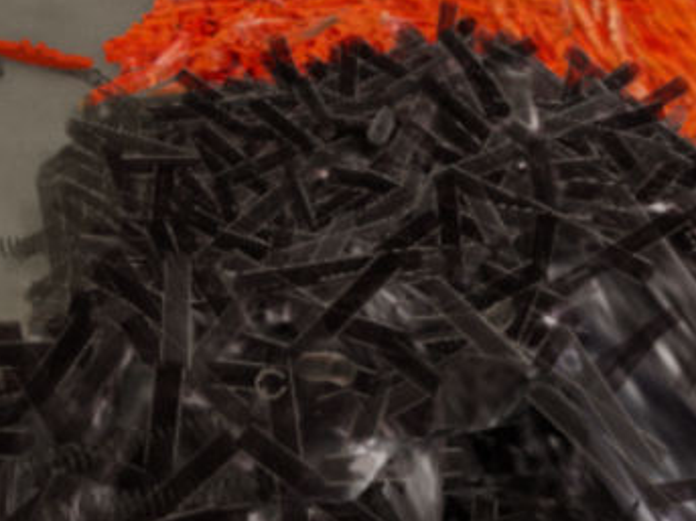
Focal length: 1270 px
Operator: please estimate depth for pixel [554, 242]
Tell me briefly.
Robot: Somewhere near 40.1cm.
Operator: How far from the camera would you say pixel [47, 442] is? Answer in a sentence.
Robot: Pixel [47, 442] sits about 35.5cm away.
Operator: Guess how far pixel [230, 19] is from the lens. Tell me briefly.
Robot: 62.7cm or so.
